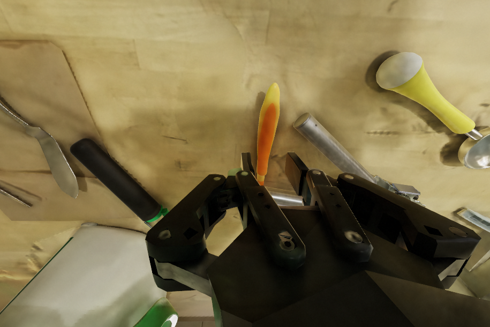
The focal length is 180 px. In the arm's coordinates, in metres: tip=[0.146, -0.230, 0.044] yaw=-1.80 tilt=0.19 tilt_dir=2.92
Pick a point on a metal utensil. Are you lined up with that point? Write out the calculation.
Metal utensil: at (59, 161)
Going straight down, the gripper lands at: (263, 150)
Gap right in the image ~ -0.206 m
Gap up in the image ~ -0.010 m
Image right, in the arm's axes = (cos(yaw), sin(yaw)) = (cos(-1.80), sin(-1.80)) = (-0.227, -0.974)
Image up, in the arm's axes = (-sin(yaw), cos(yaw)) = (0.974, -0.227)
Move = gap right * image right + gap up * image up = -0.206 * (-0.227, -0.974) + (-0.010) * (0.974, -0.227) = (0.037, 0.203) m
New position = tip + move = (0.146, -0.230) + (0.037, 0.203) = (0.183, -0.027) m
Distance to move = sqrt(0.037**2 + 0.203**2) = 0.206 m
Lined up (within 0.02 m)? 0.206 >= 0.02, so no
